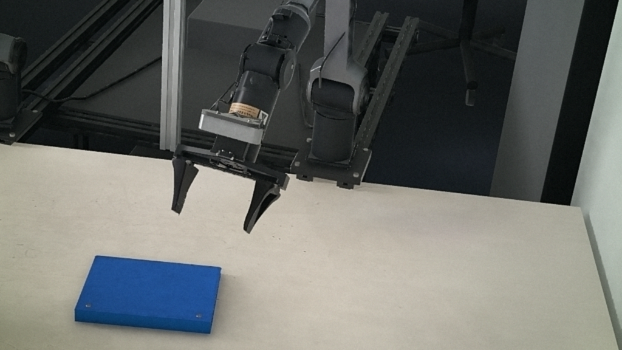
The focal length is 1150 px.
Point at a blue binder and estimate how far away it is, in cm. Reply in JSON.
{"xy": [140, 297], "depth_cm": 162.7}
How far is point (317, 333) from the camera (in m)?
1.62
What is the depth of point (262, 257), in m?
1.78
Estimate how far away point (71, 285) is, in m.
1.67
